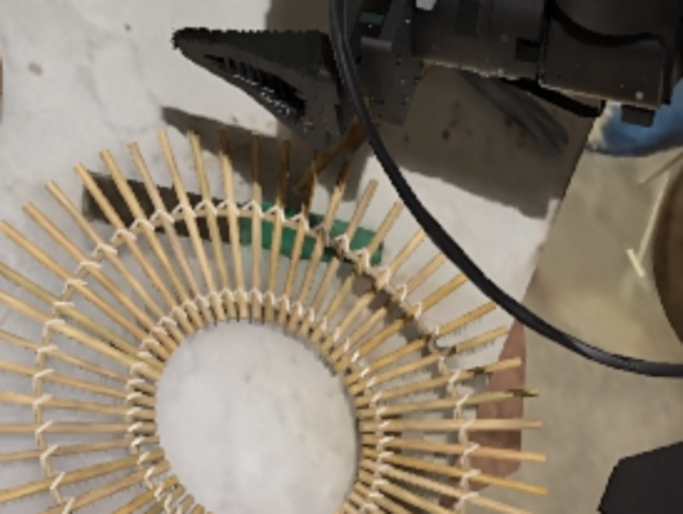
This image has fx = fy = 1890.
Is the camera closer to the point at [128, 270] than to the point at [639, 465]? -> yes
I need to know which of the point at [240, 258] and the point at [355, 91] is farther from the camera. -> The point at [240, 258] is further.
How far away does the point at [370, 273] sit from the point where this was shot? -> It's about 1.019 meters away.
What is the distance between the point at [325, 245] and the point at [355, 91], measured point to point? -> Roughly 0.300 meters.
The point at [380, 61] — depth? -> Around 0.770 meters.
How far off is the point at [325, 245] from whoever took this picture? -> About 1.024 meters.
